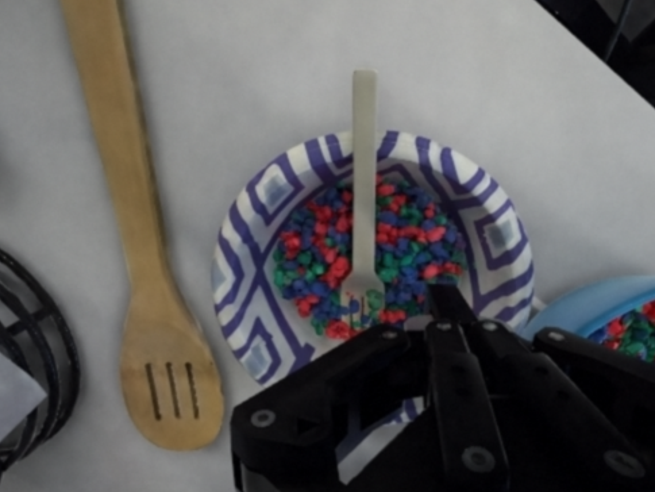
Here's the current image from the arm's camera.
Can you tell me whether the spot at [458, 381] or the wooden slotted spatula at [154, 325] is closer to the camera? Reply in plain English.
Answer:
In this photo, of the spot at [458, 381] and the wooden slotted spatula at [154, 325], the one closer to the camera is the spot at [458, 381].
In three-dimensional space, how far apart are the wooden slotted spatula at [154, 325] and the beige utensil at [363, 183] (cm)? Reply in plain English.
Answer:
Between the wooden slotted spatula at [154, 325] and the beige utensil at [363, 183], the distance is 14.9cm.
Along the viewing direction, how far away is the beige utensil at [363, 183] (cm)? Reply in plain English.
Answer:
The estimated depth of the beige utensil at [363, 183] from the camera is 15.9cm.
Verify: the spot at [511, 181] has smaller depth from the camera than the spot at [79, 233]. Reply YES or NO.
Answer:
YES.
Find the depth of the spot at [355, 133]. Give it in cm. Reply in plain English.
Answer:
The camera is separated from the spot at [355, 133] by 14.8cm.
